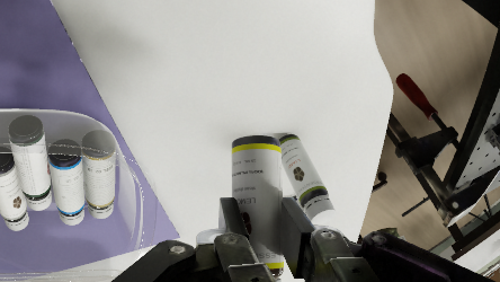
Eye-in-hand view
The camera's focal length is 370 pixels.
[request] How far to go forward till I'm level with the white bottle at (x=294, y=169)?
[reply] 4.2 inches
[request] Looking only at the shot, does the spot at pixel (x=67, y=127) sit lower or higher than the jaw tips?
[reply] Higher
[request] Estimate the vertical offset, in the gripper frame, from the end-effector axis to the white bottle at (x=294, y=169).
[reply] Down by 0.5 inches
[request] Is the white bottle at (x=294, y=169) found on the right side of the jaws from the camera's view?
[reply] Yes
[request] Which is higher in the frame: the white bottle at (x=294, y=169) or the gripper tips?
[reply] The white bottle at (x=294, y=169)
